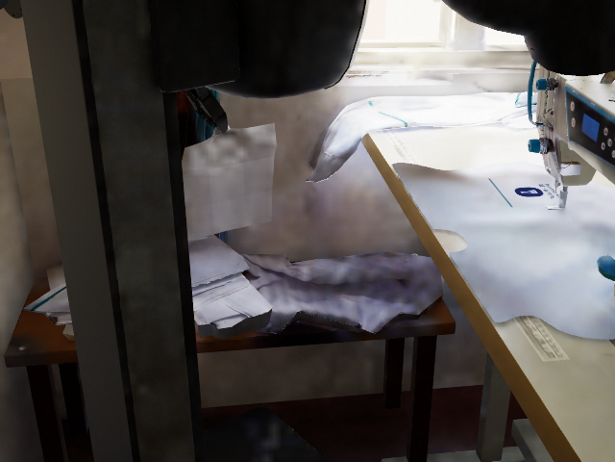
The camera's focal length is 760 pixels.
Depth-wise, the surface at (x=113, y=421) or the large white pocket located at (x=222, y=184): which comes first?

The surface at (x=113, y=421).

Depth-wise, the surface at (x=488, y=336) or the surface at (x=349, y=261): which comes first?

The surface at (x=488, y=336).

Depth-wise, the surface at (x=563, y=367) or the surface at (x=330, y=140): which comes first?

The surface at (x=563, y=367).

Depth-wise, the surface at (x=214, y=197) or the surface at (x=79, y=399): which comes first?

The surface at (x=214, y=197).

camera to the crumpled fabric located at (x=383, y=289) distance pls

Approx. 160 cm.

